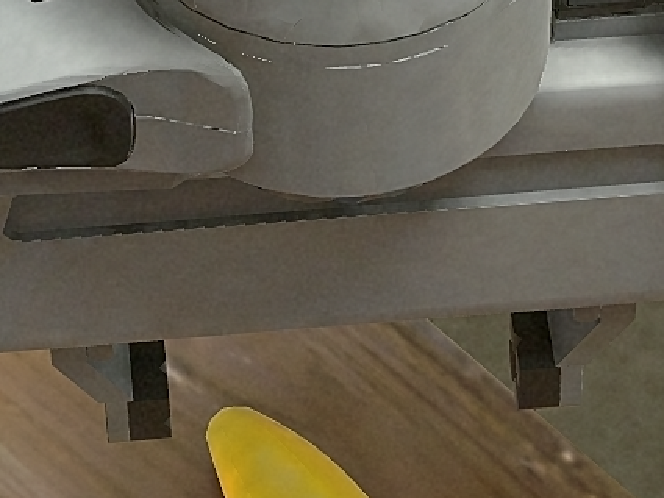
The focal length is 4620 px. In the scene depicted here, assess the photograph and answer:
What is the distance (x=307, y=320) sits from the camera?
0.998m

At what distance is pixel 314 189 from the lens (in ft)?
3.038

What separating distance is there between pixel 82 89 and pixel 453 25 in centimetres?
7.5

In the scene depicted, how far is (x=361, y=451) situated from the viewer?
1.175 metres

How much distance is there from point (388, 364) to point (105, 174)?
264 millimetres

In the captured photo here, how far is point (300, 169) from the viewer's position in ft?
3.025

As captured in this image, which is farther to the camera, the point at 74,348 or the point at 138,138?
the point at 74,348

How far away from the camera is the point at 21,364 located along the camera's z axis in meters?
1.194

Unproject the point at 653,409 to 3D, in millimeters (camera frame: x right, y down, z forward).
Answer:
(160, 80, 2291)

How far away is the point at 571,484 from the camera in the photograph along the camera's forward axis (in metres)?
1.168

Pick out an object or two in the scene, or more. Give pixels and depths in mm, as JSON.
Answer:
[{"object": "yellow banana", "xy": [260, 465], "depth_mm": 1138}]

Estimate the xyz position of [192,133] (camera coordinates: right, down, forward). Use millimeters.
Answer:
(-28, -23, 919)

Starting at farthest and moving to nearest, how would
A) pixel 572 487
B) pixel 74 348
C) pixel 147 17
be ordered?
pixel 572 487 → pixel 74 348 → pixel 147 17

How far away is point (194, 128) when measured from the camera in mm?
917

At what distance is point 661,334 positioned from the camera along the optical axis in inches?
91.42

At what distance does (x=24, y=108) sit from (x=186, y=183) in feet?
0.194

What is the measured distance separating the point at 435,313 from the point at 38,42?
128 millimetres

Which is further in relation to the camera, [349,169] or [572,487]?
[572,487]
